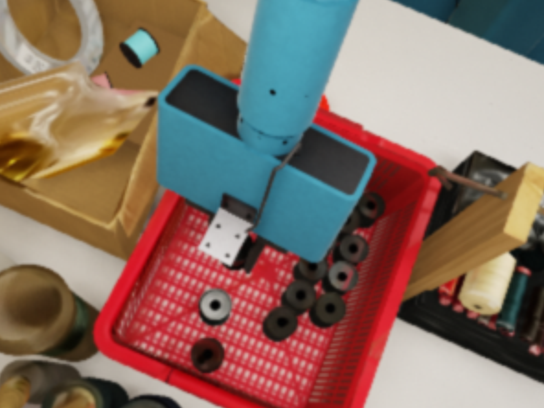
How far off is the spool near 372,201 from whoever took this picture (centimeters)? Answer: ~52.3 centimetres.
Would you say the dark green cylinder near 100,405 is behind the plastic bag near 35,116, depth-wise, from the camera's view? Answer yes or no. Answer: No.
please estimate depth for the point at 476,157
In centimeters, please. Answer: ~50.6 centimetres.
Is it the case that the point at 339,158 is closer to the camera than the point at 171,318? Answer yes or no. Answer: Yes.
What's the length of the vector from the spool near 372,201 to the plastic bag near 35,116 (centimeters)? Answer: ~32.3 centimetres.
Which one is closer to the lens, the point at 287,394 or the point at 307,192, in this image? Answer: The point at 307,192.
